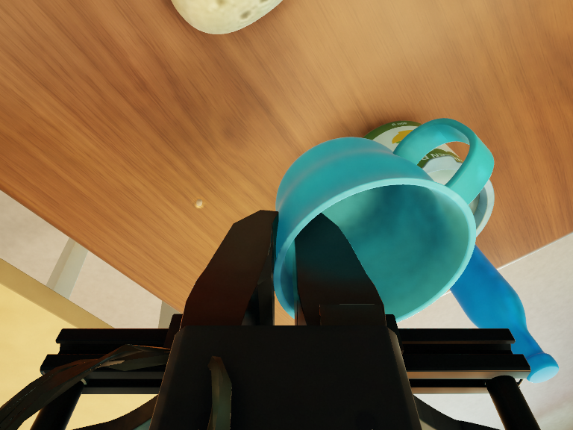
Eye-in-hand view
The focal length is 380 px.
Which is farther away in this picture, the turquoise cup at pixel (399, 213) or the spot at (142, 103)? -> The spot at (142, 103) is further.
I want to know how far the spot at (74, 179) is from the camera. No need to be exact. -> That's 8 inches.
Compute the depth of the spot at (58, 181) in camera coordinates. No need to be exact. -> The depth is 8 inches.
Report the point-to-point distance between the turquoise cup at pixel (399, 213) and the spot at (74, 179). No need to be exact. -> The distance is about 7 inches.
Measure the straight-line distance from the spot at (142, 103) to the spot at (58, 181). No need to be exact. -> Somewhere around 3 inches.
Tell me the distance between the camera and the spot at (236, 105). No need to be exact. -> Depth: 8 inches.
